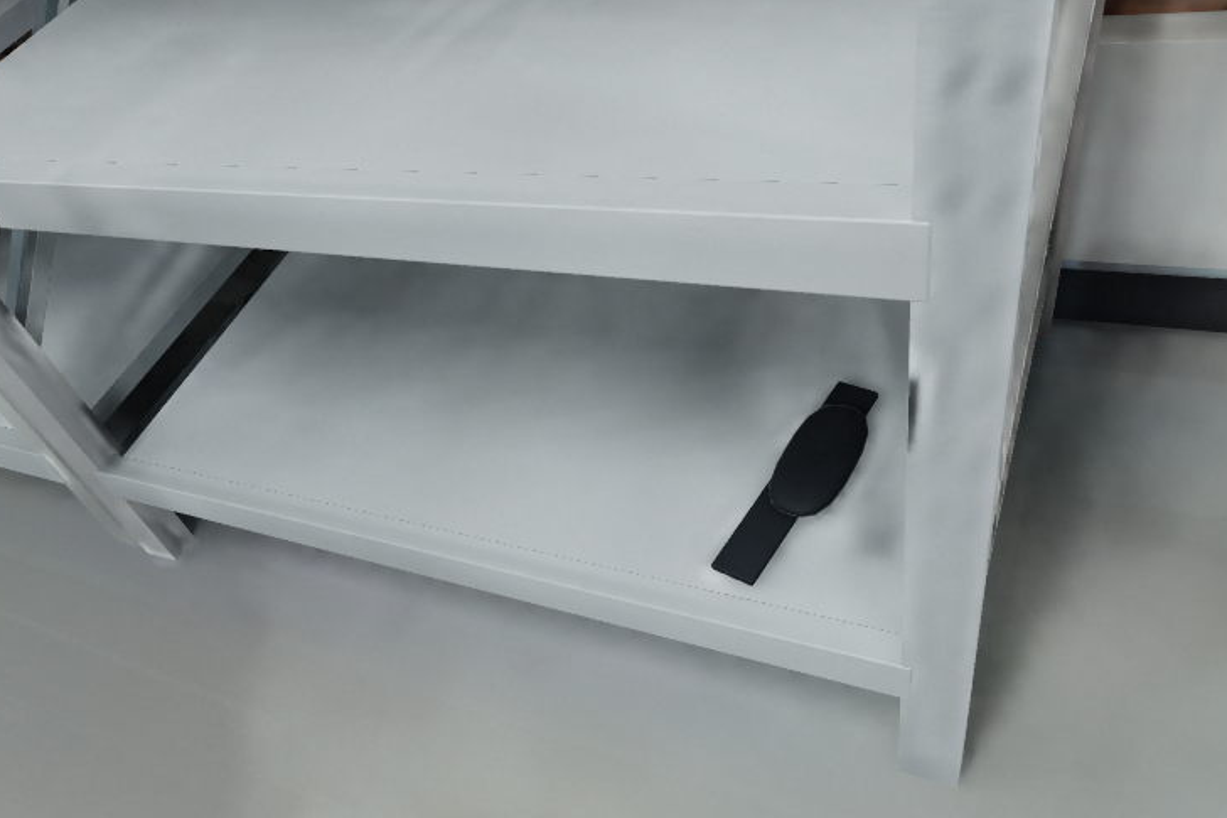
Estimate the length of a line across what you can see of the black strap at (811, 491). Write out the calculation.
Actual span ≈ 5.9 cm
Edges: (775, 468), (831, 504)
Apparent span = √((831 − 775)² + (504 − 468)²) = 67 px
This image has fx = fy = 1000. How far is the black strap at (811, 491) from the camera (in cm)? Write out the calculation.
Depth = focal length × actual span ÷ apparent span = 1000 × 5.9 ÷ 67 = 88.1 cm
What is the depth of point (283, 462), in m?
1.126
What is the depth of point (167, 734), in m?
1.157
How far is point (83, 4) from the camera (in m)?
1.051
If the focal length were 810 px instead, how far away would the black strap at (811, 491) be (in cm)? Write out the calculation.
Depth = focal length × actual span ÷ apparent span = 810 × 5.9 ÷ 67 = 71.3 cm
